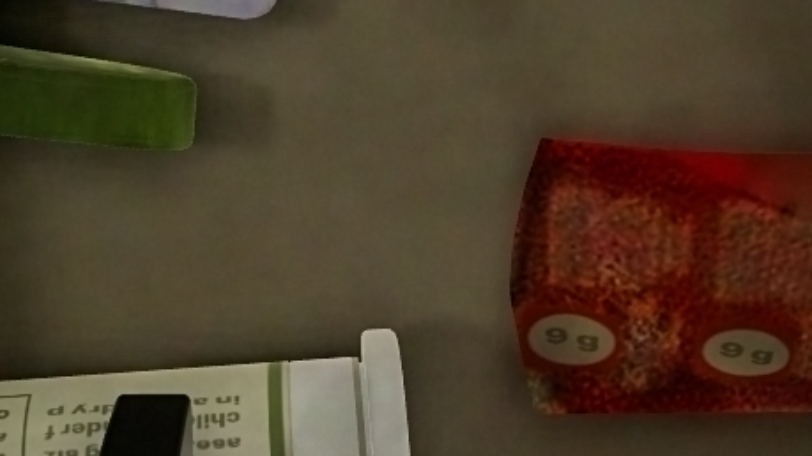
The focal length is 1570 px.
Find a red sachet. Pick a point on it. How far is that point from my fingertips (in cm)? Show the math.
Where the fingertips would meet: pixel (588, 425), depth ≈ 17.1 cm
Red sachet: pixel (749, 244), depth ≈ 20.6 cm
Ahead = object depth − fingertip depth = 20.6 − 17.1 = 3.5 cm
Right of the fingertips ≈ 2.6 cm
Down from the fingertips ≈ -2.1 cm
Total distance = √(ahead² + right² + down²) = √(3.5² + 2.6² + (-2.1)²) = 4.8 cm
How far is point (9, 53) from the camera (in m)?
0.183
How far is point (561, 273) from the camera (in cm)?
20.9
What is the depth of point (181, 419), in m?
0.147
